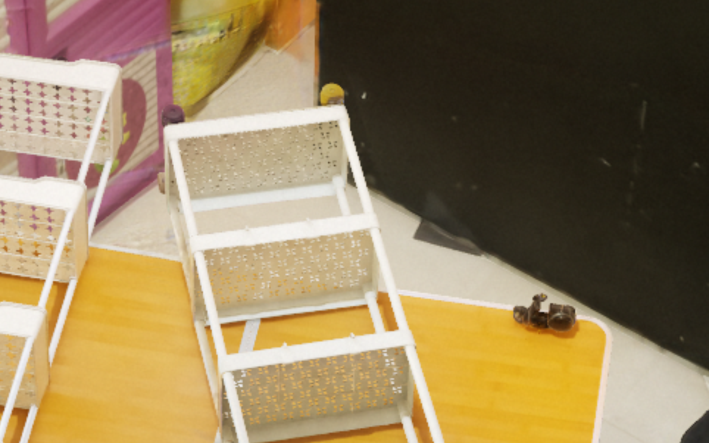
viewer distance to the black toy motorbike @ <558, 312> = 4.79 m
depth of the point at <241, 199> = 5.00 m
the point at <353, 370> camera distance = 4.59 m
